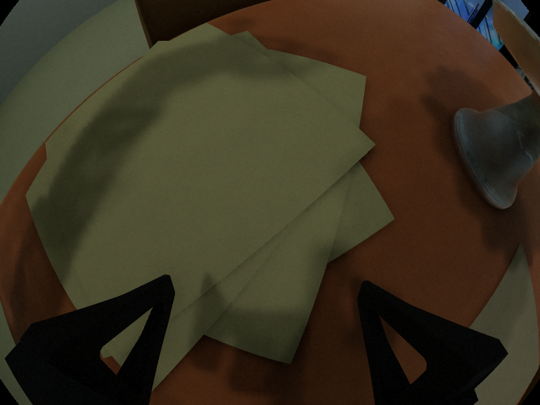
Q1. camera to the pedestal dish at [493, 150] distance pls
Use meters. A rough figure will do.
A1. 0.14 meters from the camera.

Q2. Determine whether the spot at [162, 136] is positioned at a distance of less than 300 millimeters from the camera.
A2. yes

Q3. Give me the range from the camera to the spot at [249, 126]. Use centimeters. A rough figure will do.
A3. Estimated at 18 centimeters.

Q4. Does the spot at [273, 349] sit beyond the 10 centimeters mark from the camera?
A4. yes

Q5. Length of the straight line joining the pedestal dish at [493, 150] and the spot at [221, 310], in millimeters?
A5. Straight line: 298 millimeters.

